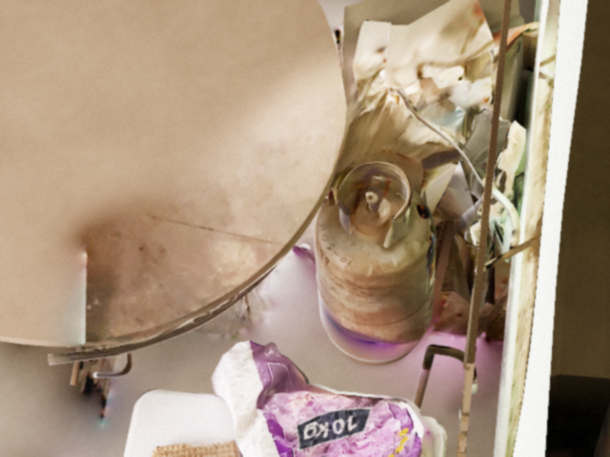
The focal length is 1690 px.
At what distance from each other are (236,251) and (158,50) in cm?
62.0

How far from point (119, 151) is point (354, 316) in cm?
76.2

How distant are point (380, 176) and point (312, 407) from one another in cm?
65.3

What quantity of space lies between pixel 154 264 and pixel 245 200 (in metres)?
0.271

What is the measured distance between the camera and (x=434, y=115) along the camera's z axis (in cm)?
418.1

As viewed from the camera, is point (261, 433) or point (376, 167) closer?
point (261, 433)

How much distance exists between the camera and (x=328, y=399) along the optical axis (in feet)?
12.826

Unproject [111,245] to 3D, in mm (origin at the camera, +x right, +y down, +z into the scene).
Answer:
(-463, 40, 4024)

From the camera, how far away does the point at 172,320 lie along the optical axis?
12.865 feet

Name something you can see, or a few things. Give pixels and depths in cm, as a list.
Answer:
- beige-brown cylindrical container (367, 281): 421.2 cm

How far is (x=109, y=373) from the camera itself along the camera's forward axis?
171.93 inches

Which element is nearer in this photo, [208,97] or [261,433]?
[261,433]

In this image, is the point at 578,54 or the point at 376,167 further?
the point at 376,167

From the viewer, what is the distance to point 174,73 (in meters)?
4.251

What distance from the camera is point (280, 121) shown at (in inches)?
164.17

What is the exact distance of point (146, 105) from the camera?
4.210m

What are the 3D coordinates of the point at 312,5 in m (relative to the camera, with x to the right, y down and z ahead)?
(0.018, -0.575, 4.335)

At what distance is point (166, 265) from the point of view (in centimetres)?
399.1
